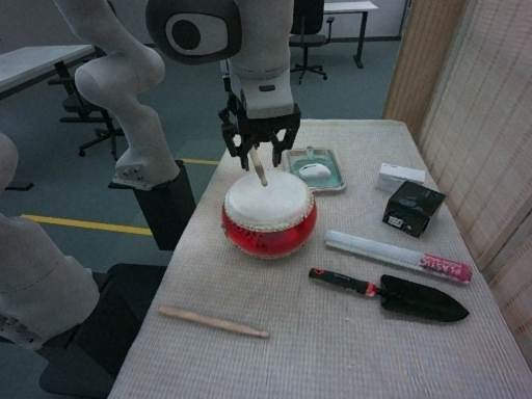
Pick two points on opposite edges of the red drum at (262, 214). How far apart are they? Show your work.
True span ≈ 22.7 cm
Endpoints: (221, 214), (316, 214)
Span in the image = 316 − 221 = 95 px
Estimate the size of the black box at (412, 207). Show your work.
True span ≈ 12.6 cm
Endpoints: (390, 197), (435, 218)
Span in the image = √((435 − 390)² + (218 − 197)²) = 50 px
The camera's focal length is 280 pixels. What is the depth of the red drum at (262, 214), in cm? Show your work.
Depth = focal length × true span / span in the image = 280 × 22.7 / 95 = 66.9 cm
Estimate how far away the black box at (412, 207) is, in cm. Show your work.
Depth = focal length × true span / span in the image = 280 × 12.6 / 50 = 70.6 cm
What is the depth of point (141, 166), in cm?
90.2
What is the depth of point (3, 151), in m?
0.458
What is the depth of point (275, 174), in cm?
74.3
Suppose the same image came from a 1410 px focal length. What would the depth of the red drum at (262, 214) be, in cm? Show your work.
Depth = focal length × true span / span in the image = 1410 × 22.7 / 95 = 336.9 cm
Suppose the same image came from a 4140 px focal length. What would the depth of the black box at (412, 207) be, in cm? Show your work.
Depth = focal length × true span / span in the image = 4140 × 12.6 / 50 = 1043.3 cm
